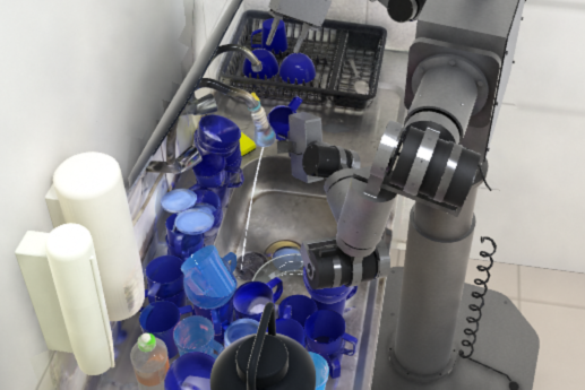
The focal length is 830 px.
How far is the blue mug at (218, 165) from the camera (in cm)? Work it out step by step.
True size ≈ 8.0 cm
Opposite edges: (218, 154), (218, 186)
Size in the image = 186 - 154 = 32 px
Depth = focal length · true size / size in the image = 830 · 8.0 / 32 = 207.5 cm
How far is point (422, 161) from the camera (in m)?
1.276
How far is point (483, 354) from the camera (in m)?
2.338
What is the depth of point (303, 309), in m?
1.749
